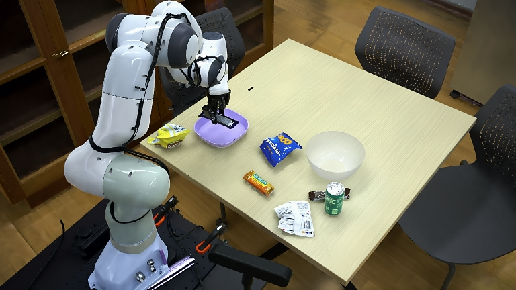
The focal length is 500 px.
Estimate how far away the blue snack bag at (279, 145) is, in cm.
187.1
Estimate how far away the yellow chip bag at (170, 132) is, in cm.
185.4
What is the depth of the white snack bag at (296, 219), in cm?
156.2
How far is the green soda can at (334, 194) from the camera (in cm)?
166.7
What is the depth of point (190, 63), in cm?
115.3
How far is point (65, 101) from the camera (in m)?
2.298
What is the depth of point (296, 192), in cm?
166.1
